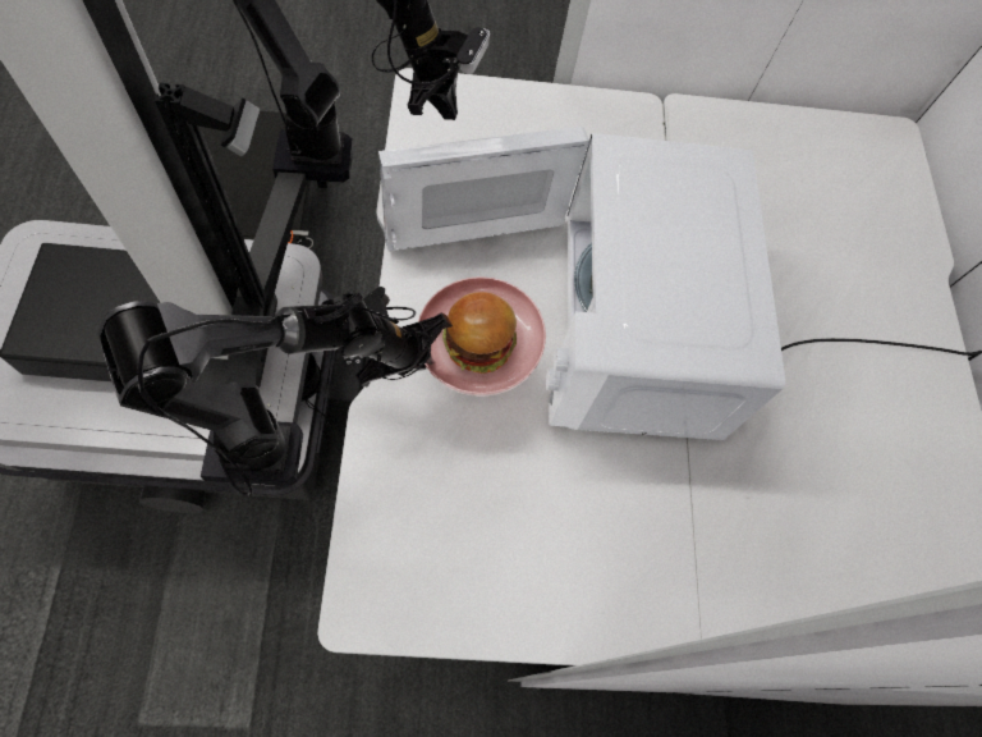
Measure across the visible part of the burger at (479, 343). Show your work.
Real span: about 12.5 cm
Endpoints: (479, 291), (479, 372)
Span in pixels = 372 - 291 = 81 px
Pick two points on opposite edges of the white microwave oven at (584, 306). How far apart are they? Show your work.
Real span: about 50.7 cm
Endpoints: (563, 129), (600, 430)
Span in pixels = sqrt((600 - 563)^2 + (430 - 129)^2) = 303 px
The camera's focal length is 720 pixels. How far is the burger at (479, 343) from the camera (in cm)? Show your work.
Distance from the camera = focal length * real span / span in pixels = 720 * 12.5 / 81 = 111.1 cm
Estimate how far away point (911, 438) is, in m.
1.305
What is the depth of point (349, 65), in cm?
256.2
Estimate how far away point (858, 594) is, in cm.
117.7
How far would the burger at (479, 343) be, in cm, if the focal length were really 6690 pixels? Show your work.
Distance from the camera = focal length * real span / span in pixels = 6690 * 12.5 / 81 = 1032.4 cm
